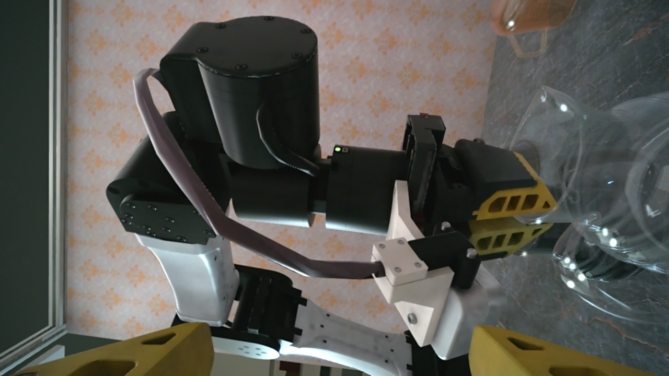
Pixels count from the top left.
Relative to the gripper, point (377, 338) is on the right.
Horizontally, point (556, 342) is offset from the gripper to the right.
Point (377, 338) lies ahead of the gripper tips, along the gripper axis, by 0.290 metres.
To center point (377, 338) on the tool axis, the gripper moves 0.049 metres right and 0.295 metres down.
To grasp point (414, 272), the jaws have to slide right.
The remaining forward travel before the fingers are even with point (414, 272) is 0.039 metres.
